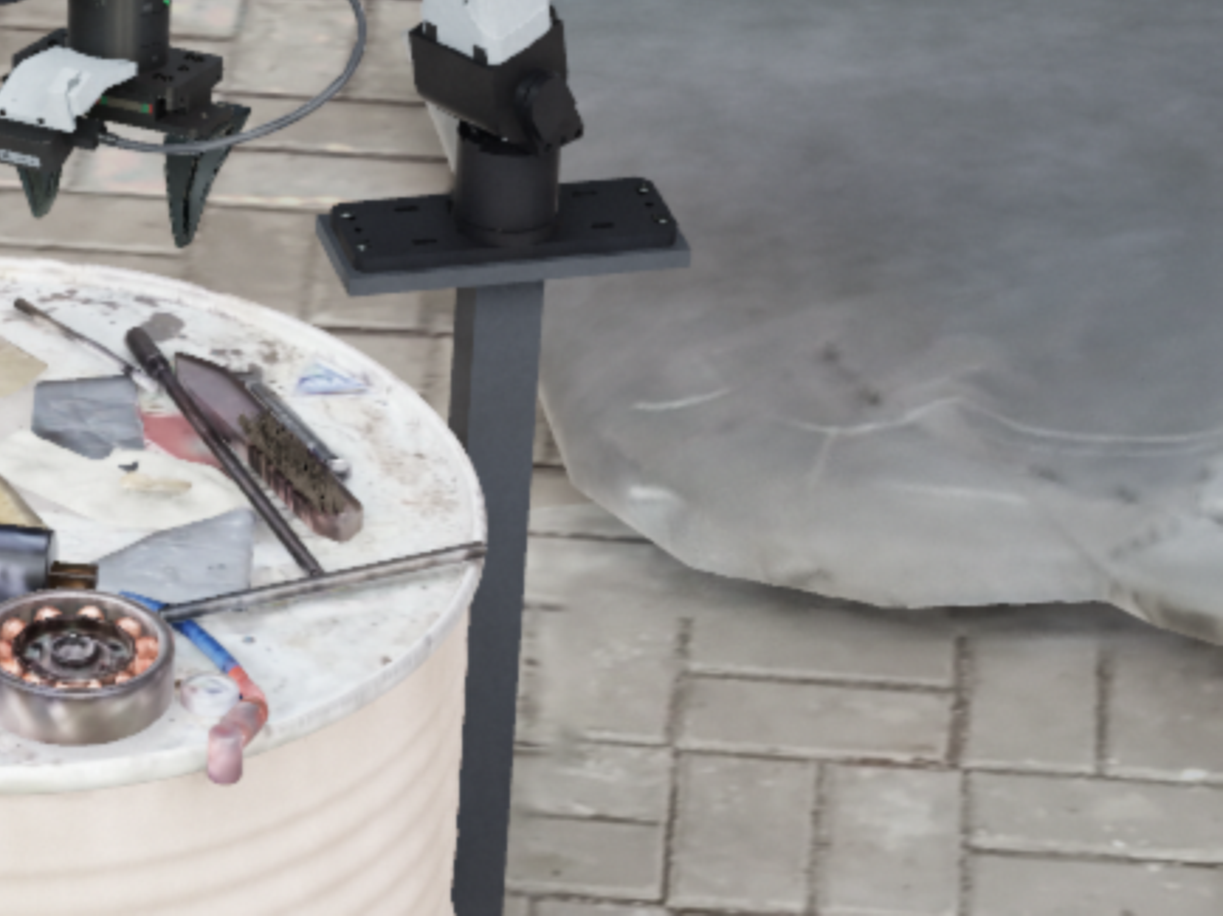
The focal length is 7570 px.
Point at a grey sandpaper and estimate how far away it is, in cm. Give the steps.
Pixel: (63, 421)
Edges: (31, 422), (140, 413)
Size in pixels = sqrt((140 - 31)**2 + (422 - 413)**2) = 109 px
True size ~ 6.3 cm
Depth = focal length * true size / size in pixels = 7570 * 6.3 / 109 = 437.5 cm
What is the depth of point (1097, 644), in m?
5.79
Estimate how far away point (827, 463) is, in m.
5.72
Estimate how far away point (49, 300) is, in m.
4.42
